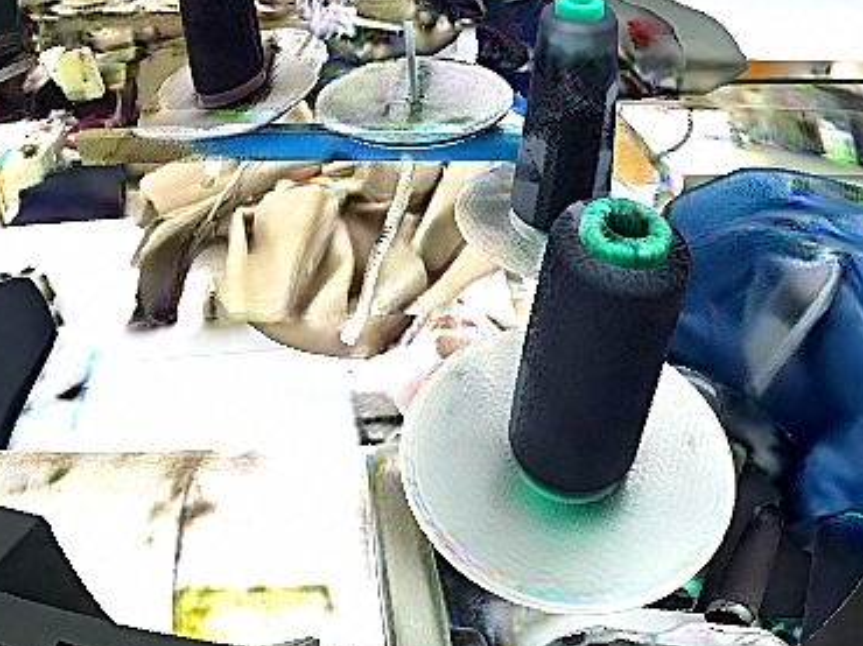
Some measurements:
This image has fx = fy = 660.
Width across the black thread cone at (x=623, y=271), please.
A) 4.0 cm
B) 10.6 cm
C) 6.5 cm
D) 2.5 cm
A)
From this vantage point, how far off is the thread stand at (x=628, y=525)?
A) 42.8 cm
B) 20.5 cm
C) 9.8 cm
B)
